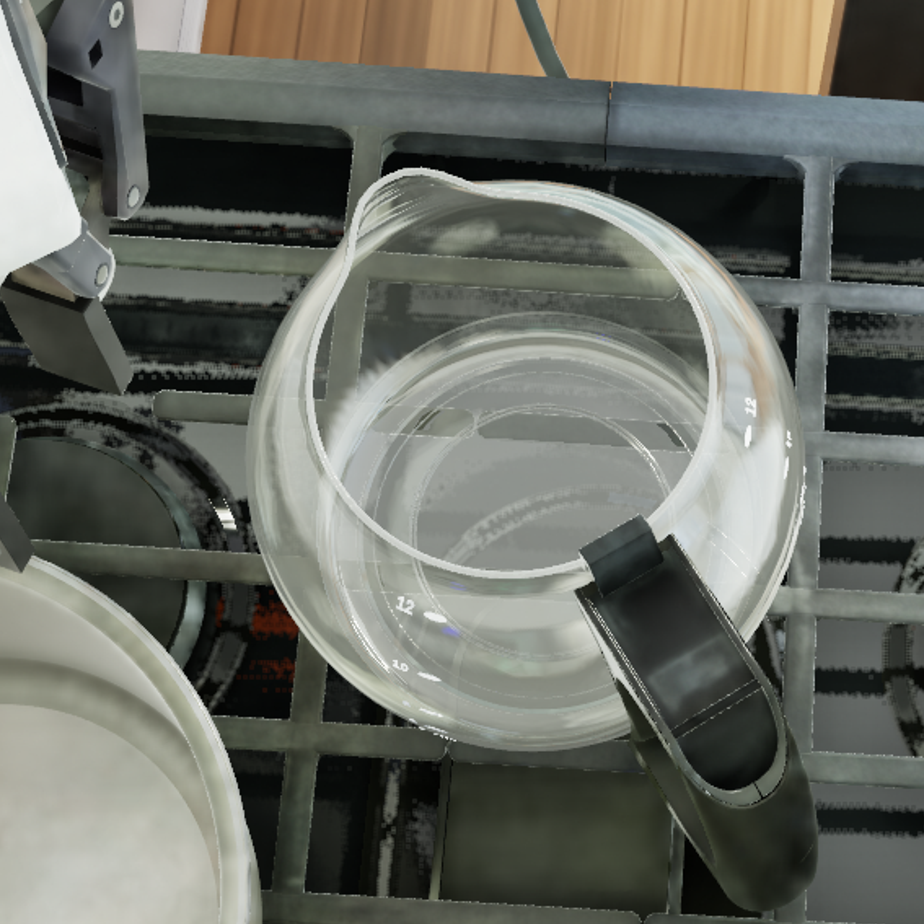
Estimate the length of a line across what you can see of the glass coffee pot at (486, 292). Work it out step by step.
Actual size ≈ 13.9 cm
Edges: (467, 742), (729, 273)
Size in pixels = √((729 - 467)² + (742 - 273)²) = 537 px
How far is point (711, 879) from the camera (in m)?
0.611
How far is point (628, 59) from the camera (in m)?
1.664
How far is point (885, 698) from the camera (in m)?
0.633
